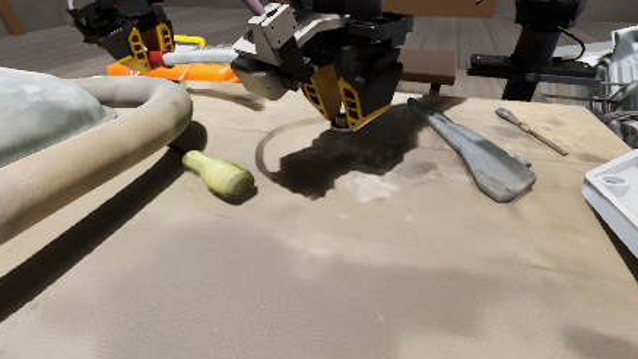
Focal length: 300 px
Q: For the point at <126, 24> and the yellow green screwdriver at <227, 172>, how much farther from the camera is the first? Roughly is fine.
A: 15 cm
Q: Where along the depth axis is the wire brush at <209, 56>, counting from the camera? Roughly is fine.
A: 40 cm
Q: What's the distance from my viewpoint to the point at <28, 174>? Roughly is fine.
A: 19 cm
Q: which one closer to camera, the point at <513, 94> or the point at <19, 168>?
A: The point at <19, 168>
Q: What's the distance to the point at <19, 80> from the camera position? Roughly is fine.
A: 28 cm
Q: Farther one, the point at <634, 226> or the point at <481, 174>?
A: The point at <481, 174>
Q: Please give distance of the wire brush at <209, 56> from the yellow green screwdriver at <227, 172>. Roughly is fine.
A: 23 cm
